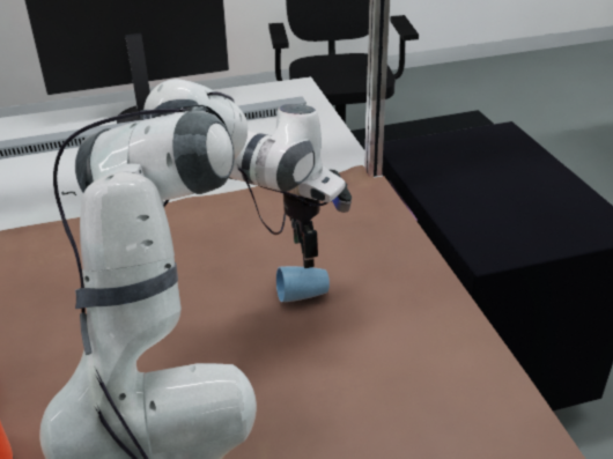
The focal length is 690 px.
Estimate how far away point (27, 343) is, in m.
1.450
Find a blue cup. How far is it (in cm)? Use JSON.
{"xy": [307, 282], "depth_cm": 149.8}
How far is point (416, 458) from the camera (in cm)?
119.1
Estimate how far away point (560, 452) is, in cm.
119.2
